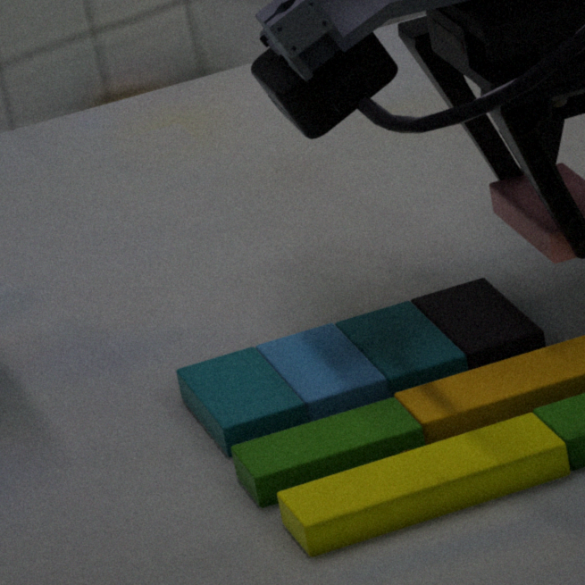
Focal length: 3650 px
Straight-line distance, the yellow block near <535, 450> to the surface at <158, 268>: 0.3 meters.
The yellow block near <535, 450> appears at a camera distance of 1.2 meters.
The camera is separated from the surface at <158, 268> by 1.5 meters.
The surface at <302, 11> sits 1.3 meters from the camera.
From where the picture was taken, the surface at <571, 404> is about 1.3 meters away.
